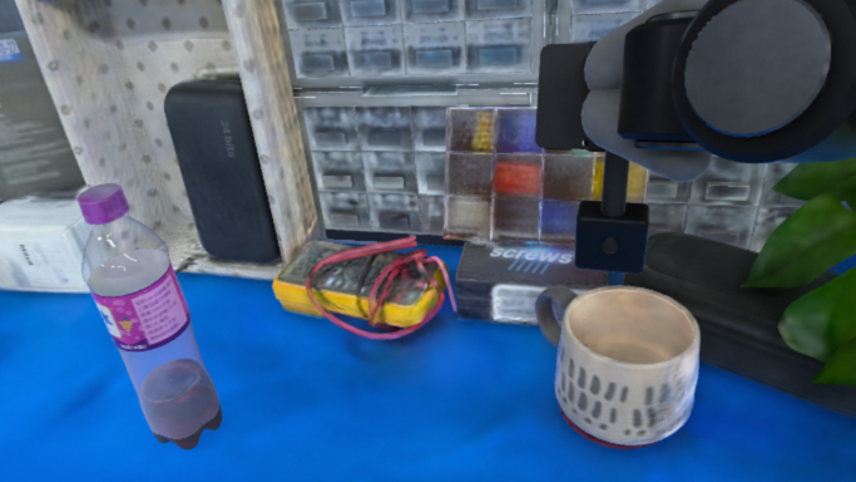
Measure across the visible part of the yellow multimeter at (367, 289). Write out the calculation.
Physical size ≈ 18.3 cm
Opposite edges: (275, 295), (451, 284)
Size in the image = √((451 − 275)² + (295 − 284)²) = 176 px
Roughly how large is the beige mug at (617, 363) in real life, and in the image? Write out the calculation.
Physical size ≈ 12.1 cm
Opposite edges: (617, 285), (617, 444)
Size in the image = 444 − 285 = 159 px
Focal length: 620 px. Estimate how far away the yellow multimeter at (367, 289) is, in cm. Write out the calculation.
Distance = focal length × physical size ÷ size in the image = 620 × 18.3 ÷ 176 = 64.5 cm
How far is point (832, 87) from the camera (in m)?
0.188
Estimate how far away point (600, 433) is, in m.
0.458
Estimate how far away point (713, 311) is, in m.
0.496
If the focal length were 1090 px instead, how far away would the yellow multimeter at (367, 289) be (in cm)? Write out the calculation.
Distance = focal length × physical size ÷ size in the image = 1090 × 18.3 ÷ 176 = 113.3 cm
